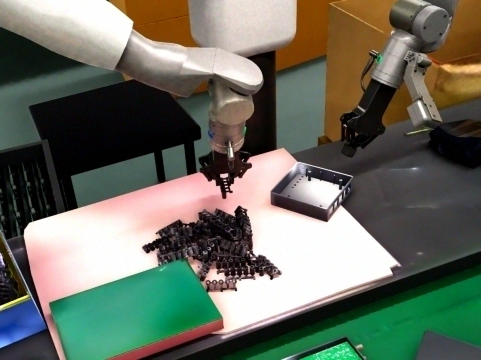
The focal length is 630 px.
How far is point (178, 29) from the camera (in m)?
2.968
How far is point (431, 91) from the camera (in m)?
1.362
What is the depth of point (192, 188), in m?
1.205
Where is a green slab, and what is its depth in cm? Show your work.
Position in the image: (97, 315)
Edge pixels: (60, 342), (207, 292)
Size in the image = sqrt((207 - 60)^2 + (342 - 292)^2) = 155 px
Real size: about 22.7 cm
Depth = focal length * real size / size in the image = 630 * 22.7 / 155 = 92.3 cm
